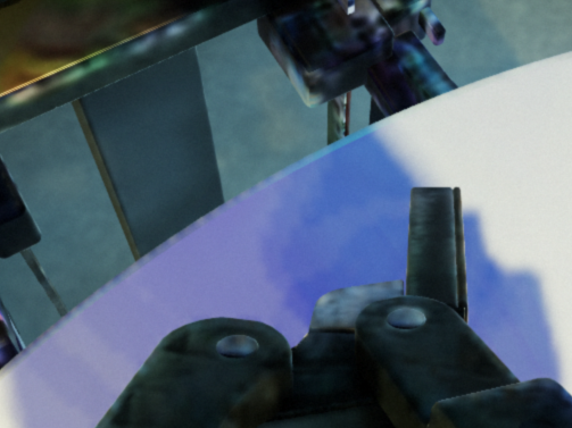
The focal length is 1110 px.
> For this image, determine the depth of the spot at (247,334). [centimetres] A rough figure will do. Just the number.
12
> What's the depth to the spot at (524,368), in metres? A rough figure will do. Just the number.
0.34
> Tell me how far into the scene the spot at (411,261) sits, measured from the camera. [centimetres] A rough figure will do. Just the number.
14
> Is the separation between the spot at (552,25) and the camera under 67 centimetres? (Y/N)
N
